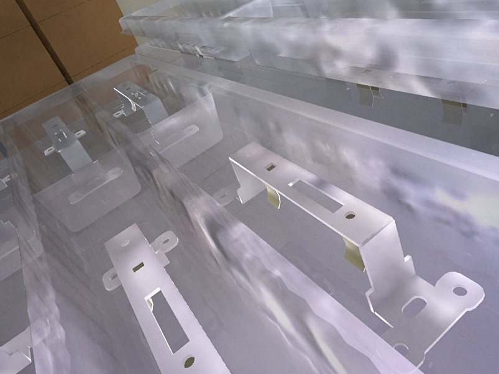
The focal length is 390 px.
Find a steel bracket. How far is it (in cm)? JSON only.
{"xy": [383, 247], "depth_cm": 9.7}
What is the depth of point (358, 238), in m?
0.094
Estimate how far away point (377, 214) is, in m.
0.099
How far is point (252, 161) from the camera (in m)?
0.138
